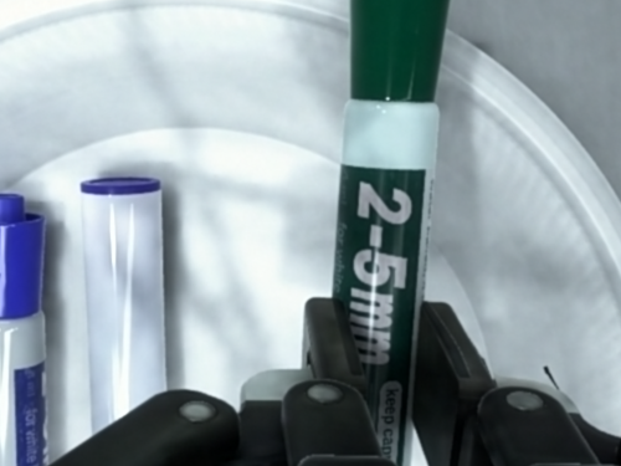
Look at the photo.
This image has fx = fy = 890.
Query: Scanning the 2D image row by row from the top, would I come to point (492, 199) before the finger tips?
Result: Yes.
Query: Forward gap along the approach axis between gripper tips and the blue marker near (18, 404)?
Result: Around 2.8 cm to go.
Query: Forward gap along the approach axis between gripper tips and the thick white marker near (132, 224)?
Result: Around 3.4 cm to go.
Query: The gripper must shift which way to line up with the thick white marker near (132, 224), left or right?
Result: Left, that's it.
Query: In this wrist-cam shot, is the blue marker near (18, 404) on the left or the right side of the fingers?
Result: From what I can see, left.
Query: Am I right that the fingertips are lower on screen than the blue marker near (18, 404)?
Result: No.
